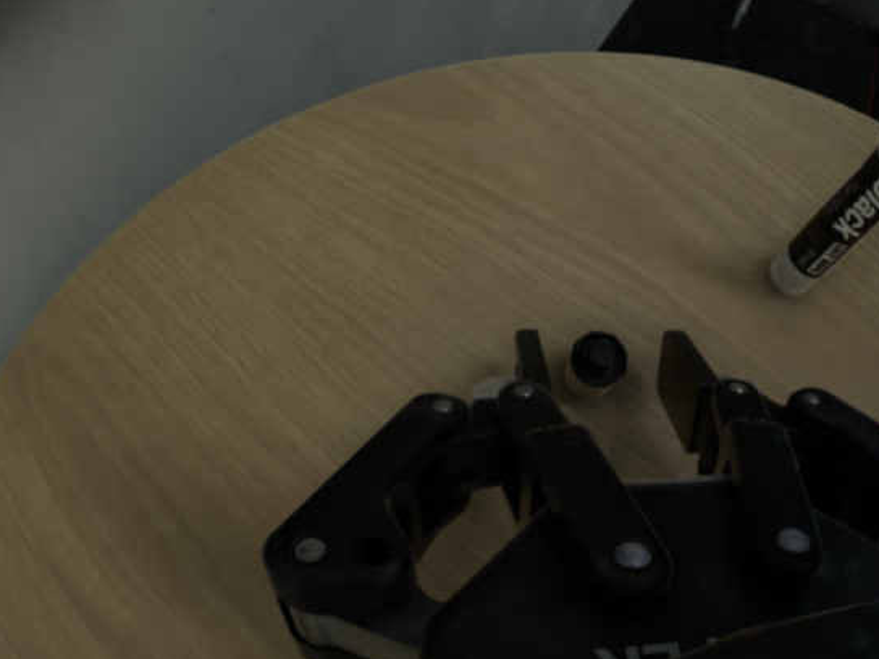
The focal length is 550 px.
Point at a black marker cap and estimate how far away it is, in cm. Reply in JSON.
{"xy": [584, 369], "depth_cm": 17.1}
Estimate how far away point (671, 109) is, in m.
0.228
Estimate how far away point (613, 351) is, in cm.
16.4
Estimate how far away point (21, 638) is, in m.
0.158
